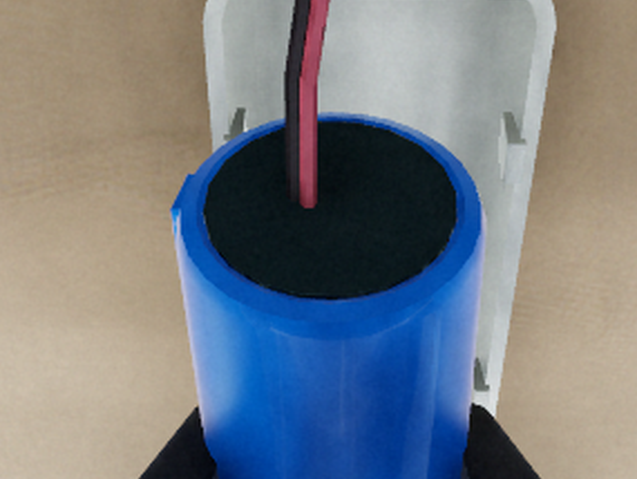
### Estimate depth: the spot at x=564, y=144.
14.4 centimeters

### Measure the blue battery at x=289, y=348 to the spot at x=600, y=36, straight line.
7.1 centimeters

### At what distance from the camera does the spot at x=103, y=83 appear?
13.9 centimeters

